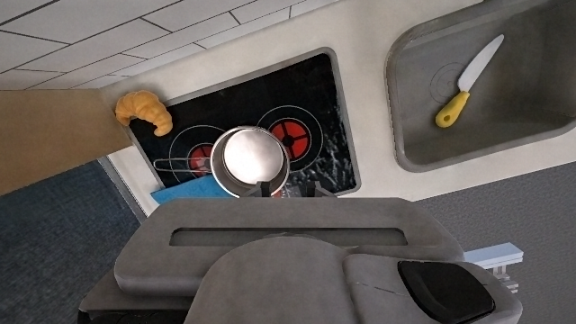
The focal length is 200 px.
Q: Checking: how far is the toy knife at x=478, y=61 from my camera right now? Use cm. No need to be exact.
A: about 29 cm
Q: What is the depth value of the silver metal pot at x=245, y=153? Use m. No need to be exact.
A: about 0.27 m
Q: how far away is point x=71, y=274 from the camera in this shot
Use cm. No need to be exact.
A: about 32 cm
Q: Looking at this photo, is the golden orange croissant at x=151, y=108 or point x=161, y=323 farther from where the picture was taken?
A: the golden orange croissant at x=151, y=108
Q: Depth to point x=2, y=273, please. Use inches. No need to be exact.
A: about 10 in
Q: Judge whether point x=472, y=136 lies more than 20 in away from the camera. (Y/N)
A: N
